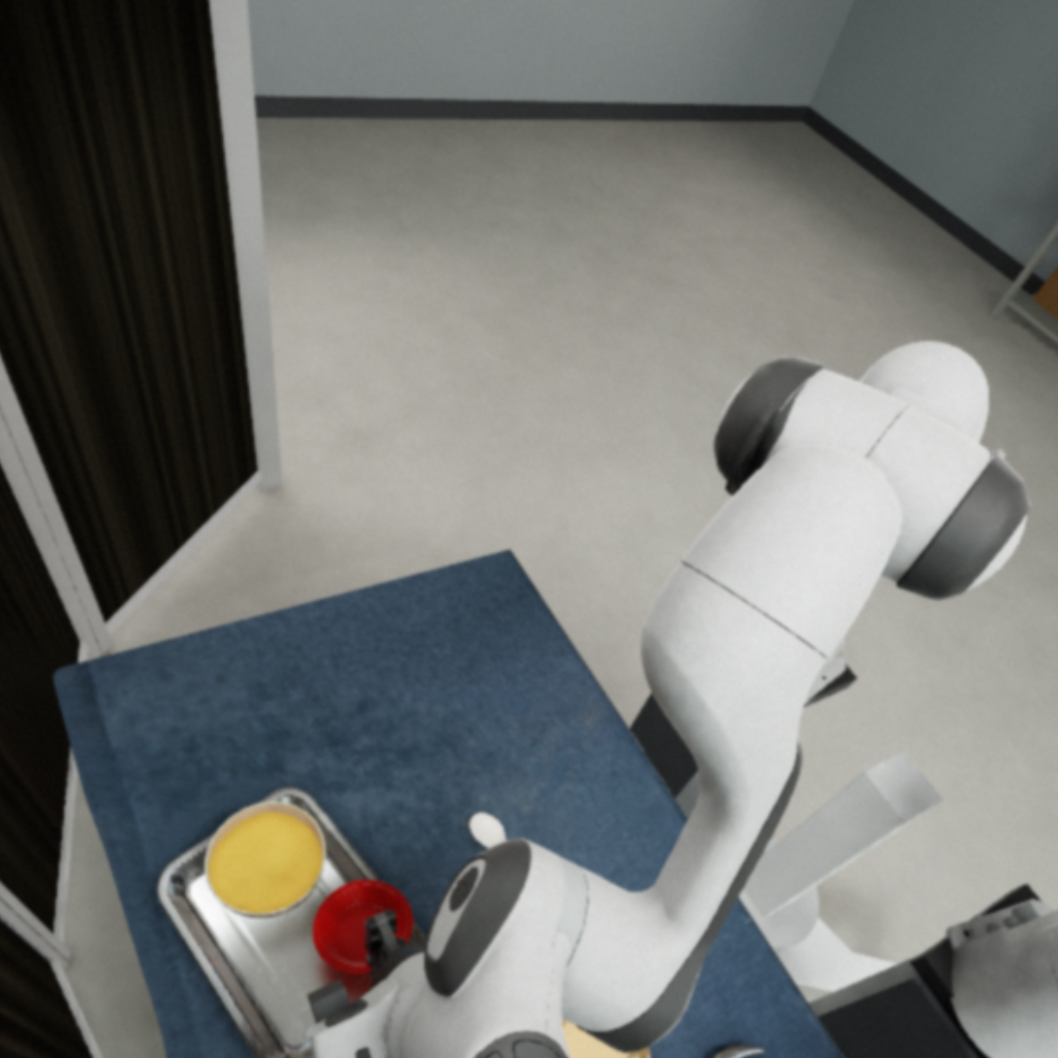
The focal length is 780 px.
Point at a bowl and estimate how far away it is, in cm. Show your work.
Pixel: (248, 854)
Opposite edges: (204, 859), (325, 859)
Size in pixels = 325 - 204 = 121 px
Real size ≈ 11.6 cm
Distance = focal length * real size / size in pixels = 780 * 11.6 / 121 = 74.8 cm
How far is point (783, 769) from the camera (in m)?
0.49
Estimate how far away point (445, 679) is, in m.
1.02
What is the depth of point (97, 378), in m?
1.38
